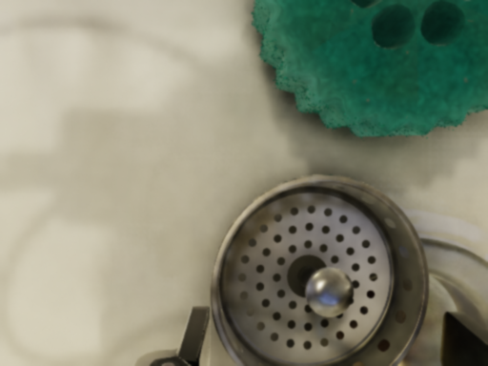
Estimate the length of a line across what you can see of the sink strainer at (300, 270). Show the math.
Actual span ≈ 8.0 cm
Edges: (212, 270), (427, 270)
Apparent span = 427 - 212 = 215 px
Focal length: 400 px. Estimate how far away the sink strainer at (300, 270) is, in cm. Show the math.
Distance from the camera = focal length × actual span / apparent span = 400 × 8.0 / 215 = 14.9 cm
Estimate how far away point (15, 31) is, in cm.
16.2
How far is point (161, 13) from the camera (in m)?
0.163
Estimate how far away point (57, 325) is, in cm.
17.5
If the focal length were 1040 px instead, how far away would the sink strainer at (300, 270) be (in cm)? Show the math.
Distance from the camera = focal length × actual span / apparent span = 1040 × 8.0 / 215 = 38.7 cm
